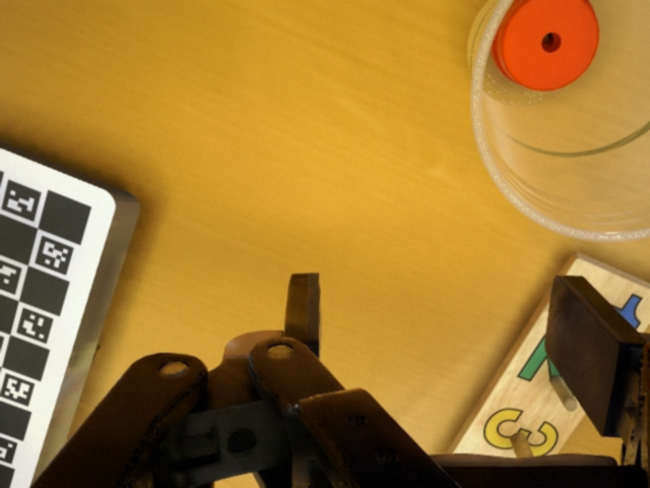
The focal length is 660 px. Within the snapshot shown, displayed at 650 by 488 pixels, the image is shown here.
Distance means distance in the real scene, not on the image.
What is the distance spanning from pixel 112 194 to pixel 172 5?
0.279 feet

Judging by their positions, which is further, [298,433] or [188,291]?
[188,291]

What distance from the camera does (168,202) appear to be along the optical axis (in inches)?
12.37

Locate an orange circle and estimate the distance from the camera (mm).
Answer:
[536,19], 253 mm

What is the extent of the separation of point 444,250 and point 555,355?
16.5 centimetres

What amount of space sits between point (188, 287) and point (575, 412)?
8.40 inches

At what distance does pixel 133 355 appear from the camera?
347mm

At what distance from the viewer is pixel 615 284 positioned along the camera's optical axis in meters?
0.320

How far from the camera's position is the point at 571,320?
0.151m

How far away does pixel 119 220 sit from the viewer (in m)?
0.296

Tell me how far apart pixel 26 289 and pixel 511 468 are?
27.3cm

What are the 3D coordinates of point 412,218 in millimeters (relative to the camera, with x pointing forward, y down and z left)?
(318, -13, -42)

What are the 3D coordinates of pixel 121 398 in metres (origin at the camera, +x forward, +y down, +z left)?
(0.105, 0.025, 0.033)

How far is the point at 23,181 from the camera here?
11.39 inches

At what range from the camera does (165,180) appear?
1.017 feet

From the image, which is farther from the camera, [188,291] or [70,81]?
[188,291]

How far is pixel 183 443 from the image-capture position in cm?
11.5

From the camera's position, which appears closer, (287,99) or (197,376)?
(197,376)
